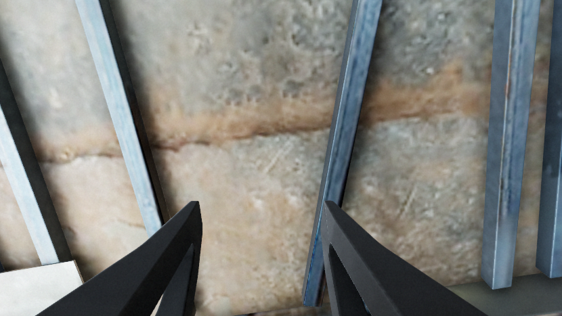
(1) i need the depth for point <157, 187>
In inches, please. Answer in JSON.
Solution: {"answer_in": 6.7}
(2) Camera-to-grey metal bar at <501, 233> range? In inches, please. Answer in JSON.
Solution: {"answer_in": 7.0}
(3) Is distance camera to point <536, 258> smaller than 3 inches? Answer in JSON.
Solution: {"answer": false}
